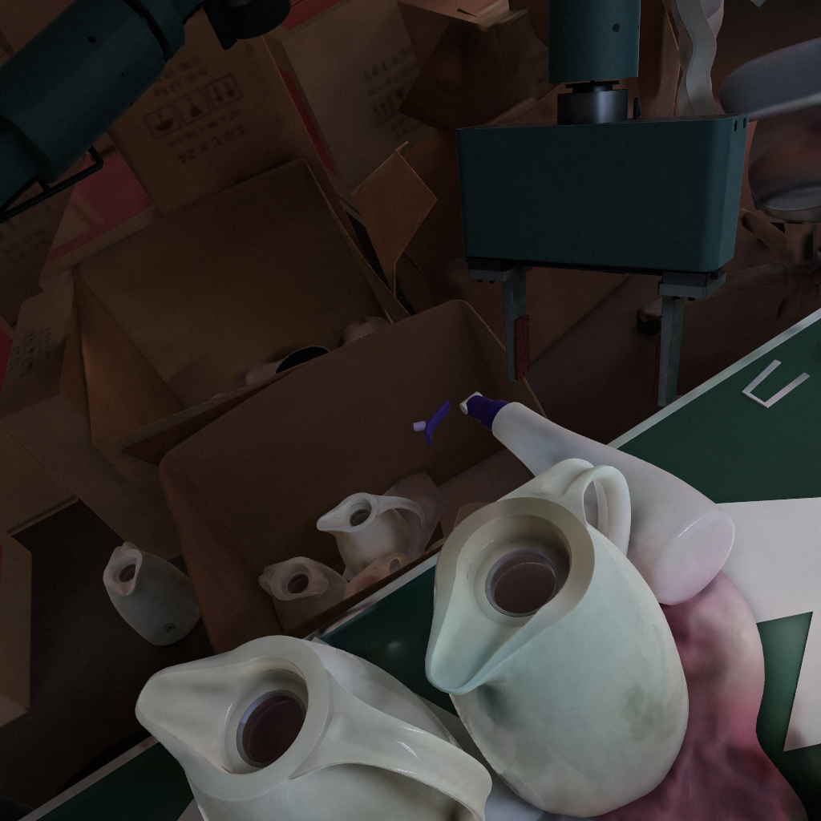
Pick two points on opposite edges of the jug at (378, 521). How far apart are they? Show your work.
Actual span ~ 16.8 cm
Edges: (339, 552), (409, 499)
Span in the image = sqrt((409 - 339)**2 + (552 - 499)**2) = 88 px
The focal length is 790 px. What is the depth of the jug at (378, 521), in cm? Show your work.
Depth = focal length * actual span / span in the image = 790 * 16.8 / 88 = 150.8 cm
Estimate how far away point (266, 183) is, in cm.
177.7
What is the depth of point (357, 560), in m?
1.479
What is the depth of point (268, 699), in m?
0.457
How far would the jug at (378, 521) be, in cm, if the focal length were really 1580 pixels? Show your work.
Depth = focal length * actual span / span in the image = 1580 * 16.8 / 88 = 301.6 cm
